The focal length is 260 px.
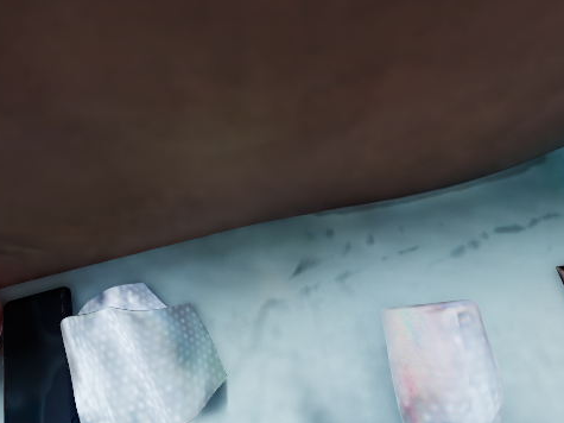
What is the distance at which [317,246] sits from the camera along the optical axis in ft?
0.972

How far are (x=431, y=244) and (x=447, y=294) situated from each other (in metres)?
0.053

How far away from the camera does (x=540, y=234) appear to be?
31.6cm

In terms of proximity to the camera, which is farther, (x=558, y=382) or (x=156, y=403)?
(x=558, y=382)

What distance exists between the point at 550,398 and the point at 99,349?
42.6 centimetres

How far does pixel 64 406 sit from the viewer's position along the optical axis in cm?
21.9

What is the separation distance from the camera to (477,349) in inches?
8.08

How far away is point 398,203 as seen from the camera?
0.317 meters

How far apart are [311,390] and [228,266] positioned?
0.492 feet

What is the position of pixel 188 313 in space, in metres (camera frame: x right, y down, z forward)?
(-0.101, 0.109, 0.251)

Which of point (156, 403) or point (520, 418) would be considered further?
point (520, 418)

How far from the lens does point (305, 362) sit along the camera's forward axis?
0.849 ft

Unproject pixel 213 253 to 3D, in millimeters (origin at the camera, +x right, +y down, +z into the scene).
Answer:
(-83, 52, 286)

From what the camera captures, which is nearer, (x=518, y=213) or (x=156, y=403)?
(x=156, y=403)

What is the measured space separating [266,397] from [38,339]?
25.1 centimetres

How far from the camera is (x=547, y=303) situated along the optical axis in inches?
11.55

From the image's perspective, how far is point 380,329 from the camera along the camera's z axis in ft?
0.899
